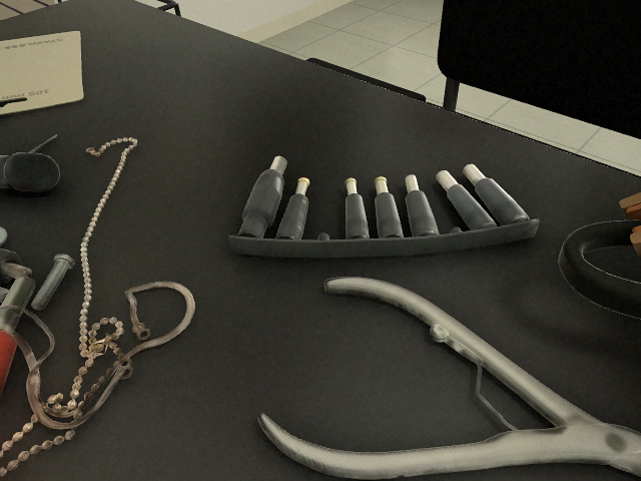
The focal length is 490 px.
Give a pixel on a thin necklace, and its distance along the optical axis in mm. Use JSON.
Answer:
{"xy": [35, 374], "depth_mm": 157}

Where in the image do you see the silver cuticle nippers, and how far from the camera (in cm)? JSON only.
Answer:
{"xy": [523, 448], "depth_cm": 13.0}

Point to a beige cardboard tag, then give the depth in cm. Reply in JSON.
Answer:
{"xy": [21, 70], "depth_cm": 33.0}

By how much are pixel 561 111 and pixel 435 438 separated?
0.815 m

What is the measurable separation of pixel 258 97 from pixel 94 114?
9.6 cm

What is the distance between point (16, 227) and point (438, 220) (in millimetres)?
183

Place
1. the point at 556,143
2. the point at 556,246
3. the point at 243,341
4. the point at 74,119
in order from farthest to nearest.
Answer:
the point at 556,143
the point at 74,119
the point at 556,246
the point at 243,341

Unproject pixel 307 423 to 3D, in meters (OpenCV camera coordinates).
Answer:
(-0.004, 0.054, 0.144)

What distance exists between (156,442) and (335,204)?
118mm

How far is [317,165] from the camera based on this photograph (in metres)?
0.238

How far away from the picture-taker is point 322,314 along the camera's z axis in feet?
0.567

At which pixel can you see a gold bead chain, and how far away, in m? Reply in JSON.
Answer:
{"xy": [85, 239], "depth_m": 0.204}

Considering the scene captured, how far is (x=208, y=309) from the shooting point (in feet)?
0.581

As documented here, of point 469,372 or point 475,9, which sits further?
point 475,9

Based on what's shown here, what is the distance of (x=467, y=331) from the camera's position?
158 millimetres

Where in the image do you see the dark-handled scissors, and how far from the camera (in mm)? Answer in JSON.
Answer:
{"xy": [582, 238], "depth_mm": 153}

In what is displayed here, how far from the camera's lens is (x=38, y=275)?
194mm

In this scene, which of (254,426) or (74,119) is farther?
(74,119)

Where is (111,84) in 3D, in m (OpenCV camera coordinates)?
(-0.133, -0.100, 0.314)

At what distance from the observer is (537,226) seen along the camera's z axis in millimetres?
190

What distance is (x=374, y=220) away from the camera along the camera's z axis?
0.207 m

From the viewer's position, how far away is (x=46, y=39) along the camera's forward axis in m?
0.370

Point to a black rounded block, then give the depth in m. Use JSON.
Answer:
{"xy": [40, 176], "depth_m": 0.222}
